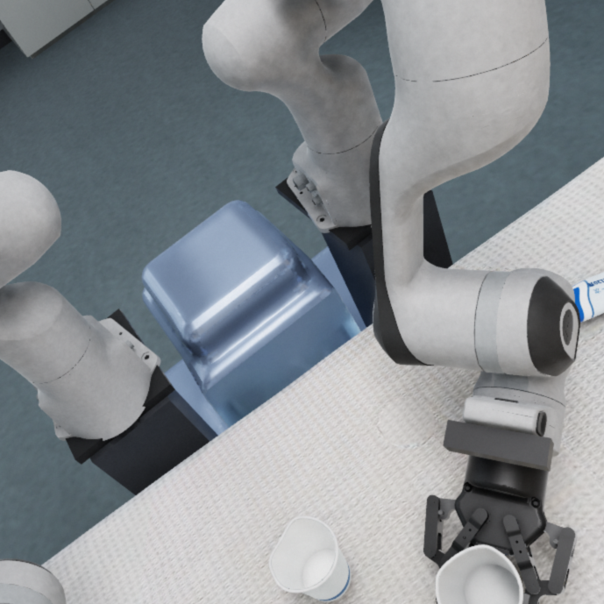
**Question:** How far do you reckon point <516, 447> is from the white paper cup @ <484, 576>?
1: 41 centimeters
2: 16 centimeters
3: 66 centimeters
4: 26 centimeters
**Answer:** 2

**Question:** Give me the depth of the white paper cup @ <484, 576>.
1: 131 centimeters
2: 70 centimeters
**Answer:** 2

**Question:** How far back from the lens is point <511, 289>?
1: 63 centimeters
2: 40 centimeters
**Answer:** 1

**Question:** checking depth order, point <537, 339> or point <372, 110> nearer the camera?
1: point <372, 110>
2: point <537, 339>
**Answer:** 2

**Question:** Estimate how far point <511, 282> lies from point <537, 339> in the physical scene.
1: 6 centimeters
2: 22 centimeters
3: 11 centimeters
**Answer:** 1

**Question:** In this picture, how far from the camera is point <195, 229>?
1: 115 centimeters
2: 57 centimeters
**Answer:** 1

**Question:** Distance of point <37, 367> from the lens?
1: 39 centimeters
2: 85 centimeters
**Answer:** 2

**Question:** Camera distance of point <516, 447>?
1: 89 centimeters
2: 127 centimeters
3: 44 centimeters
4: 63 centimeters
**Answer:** 4

